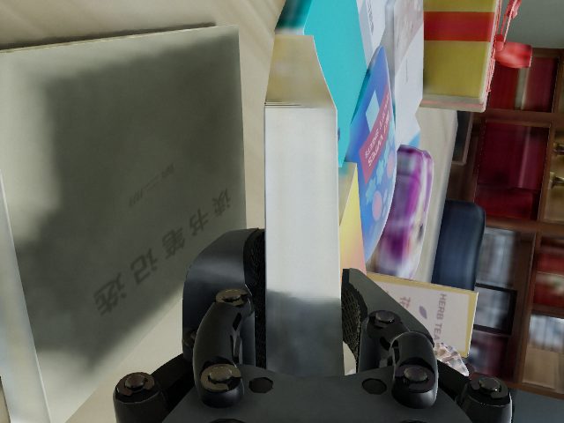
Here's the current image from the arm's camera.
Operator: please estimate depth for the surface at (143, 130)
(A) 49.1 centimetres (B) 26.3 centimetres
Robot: B
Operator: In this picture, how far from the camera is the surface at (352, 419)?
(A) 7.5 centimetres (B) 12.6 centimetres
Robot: B
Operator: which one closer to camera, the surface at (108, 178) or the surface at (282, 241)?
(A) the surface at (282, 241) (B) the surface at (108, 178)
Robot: A
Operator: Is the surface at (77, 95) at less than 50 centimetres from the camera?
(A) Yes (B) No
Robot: A
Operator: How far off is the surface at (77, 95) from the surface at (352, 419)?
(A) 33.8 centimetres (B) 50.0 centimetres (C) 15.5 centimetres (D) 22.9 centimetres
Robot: C
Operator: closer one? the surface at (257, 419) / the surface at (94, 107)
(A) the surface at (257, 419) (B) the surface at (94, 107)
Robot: A
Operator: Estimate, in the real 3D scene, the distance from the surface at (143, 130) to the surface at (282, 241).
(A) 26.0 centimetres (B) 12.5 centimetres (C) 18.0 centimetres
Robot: B
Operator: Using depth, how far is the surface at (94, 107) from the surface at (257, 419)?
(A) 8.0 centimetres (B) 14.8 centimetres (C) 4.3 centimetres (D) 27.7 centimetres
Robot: B
